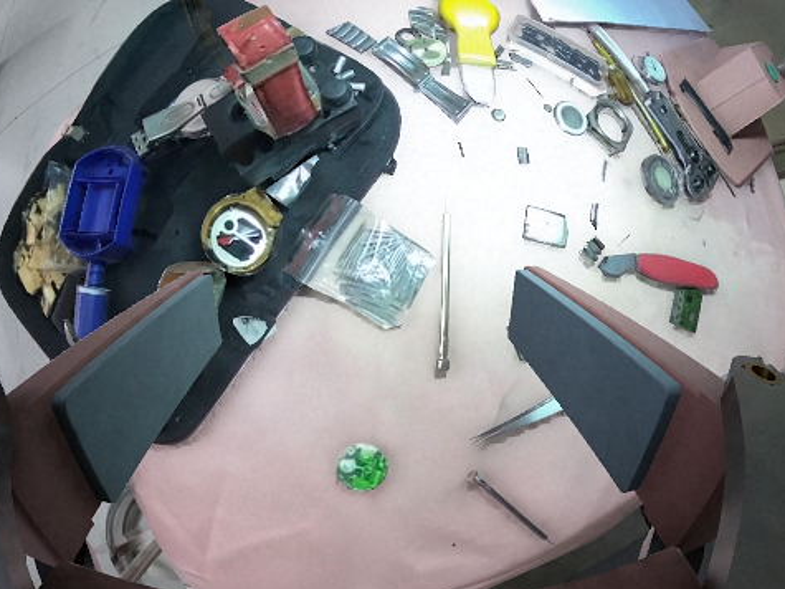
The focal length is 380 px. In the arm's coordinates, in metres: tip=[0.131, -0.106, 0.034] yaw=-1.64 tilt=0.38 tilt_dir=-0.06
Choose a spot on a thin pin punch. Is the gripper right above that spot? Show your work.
Thin pin punch: pixel (447, 220)
Where the gripper would land: (364, 301)
Error right in the picture ≈ 0.041 m
Error up in the picture ≈ 0.039 m
Picture right, in the arm's axes = (cos(yaw), sin(yaw)) = (cos(-1.64), sin(-1.64)) = (-0.069, -0.998)
Picture up, in the arm's axes = (-sin(yaw), cos(yaw)) = (0.998, -0.069)
Move = error right × picture right + error up × picture up = 0.041 × (-0.069, -0.998) + 0.039 × (0.998, -0.069) = (0.036, -0.044) m
Target = tip + move = (0.131, -0.106) + (0.036, -0.044) = (0.167, -0.150) m
Length of the move = √(0.036² + (-0.044)²) = 0.057 m
Lined up (within 0.02 m)? 0.057 ≥ 0.02, so no
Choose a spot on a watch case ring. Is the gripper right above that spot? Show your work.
Watch case ring: pixel (605, 108)
Where the gripper would land: (364, 301)
Error right in the picture ≈ 0.150 m
Error up in the picture ≈ 0.118 m
Picture right, in the arm's axes = (cos(yaw), sin(yaw)) = (cos(-1.64), sin(-1.64)) = (-0.069, -0.998)
Picture up, in the arm's axes = (-sin(yaw), cos(yaw)) = (0.998, -0.069)
Move = error right × picture right + error up × picture up = 0.150 × (-0.069, -0.998) + 0.118 × (0.998, -0.069) = (0.107, -0.158) m
Target = tip + move = (0.131, -0.106) + (0.107, -0.158) = (0.238, -0.264) m
Length of the move = √(0.107² + (-0.158)²) = 0.191 m
Lined up (within 0.02 m)? 0.191 ≥ 0.02, so no
